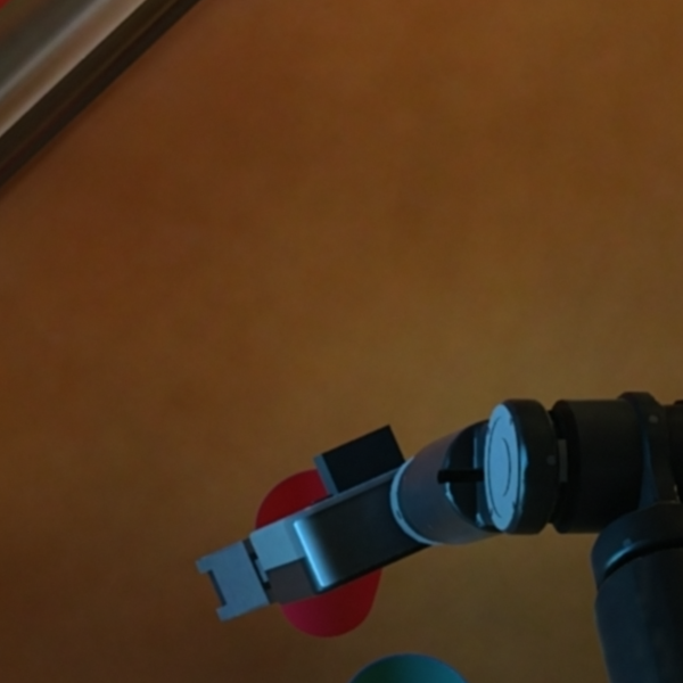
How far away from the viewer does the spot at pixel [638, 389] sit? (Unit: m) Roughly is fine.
Roughly 1.9 meters from the viewpoint.
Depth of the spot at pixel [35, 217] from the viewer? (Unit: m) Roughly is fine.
Looks like 2.0 meters.
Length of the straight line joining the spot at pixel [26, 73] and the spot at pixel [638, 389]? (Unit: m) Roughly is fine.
I'd say 0.5 meters.
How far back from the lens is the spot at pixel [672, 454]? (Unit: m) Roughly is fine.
It's 1.3 meters away.
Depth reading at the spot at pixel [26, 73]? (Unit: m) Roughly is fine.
Maybe 2.0 meters.
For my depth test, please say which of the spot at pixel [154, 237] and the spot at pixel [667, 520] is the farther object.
The spot at pixel [154, 237] is farther.
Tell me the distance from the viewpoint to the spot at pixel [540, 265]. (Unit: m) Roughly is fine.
2.0 meters from the camera.
